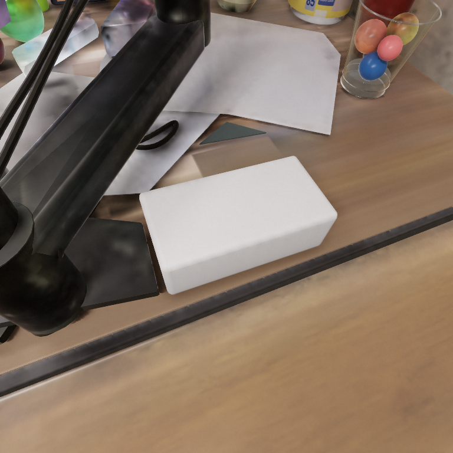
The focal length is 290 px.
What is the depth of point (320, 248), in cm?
26.5
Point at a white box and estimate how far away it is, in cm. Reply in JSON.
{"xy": [260, 208], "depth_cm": 22.4}
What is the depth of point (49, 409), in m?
0.144
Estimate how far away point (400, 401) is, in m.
0.155
